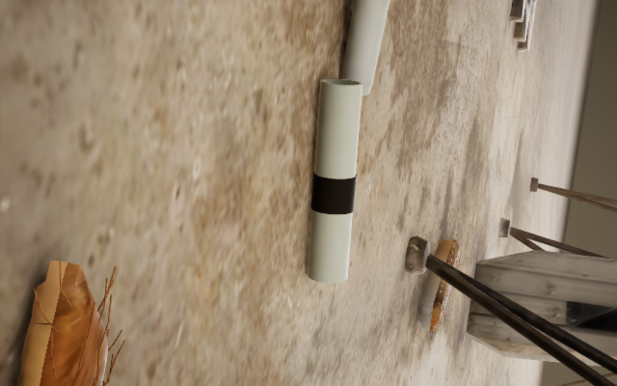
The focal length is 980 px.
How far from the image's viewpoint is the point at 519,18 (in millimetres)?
1065

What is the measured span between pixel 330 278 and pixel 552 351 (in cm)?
25.4

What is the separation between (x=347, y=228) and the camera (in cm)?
42.6

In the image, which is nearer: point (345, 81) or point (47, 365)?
point (47, 365)

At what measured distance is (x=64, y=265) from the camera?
22.0 centimetres

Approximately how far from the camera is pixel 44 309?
0.219m

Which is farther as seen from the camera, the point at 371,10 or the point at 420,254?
the point at 420,254

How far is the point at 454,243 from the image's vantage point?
2.592 feet

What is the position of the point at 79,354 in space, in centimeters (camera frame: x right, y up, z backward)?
(-5.1, -3.6, -22.0)

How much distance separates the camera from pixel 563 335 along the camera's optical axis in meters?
0.648

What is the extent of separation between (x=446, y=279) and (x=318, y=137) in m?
0.271

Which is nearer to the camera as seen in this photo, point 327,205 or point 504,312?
point 327,205

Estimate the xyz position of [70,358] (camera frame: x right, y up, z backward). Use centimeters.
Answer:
(-5.3, -3.7, -21.8)

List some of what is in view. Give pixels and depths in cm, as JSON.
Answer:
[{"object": "brown chair", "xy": [471, 287], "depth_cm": 65.4}, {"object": "short grey tube", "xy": [348, 96], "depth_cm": 40.9}]

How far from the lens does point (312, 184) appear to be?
1.396ft

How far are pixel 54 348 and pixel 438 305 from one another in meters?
0.550

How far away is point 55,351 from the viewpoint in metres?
0.216
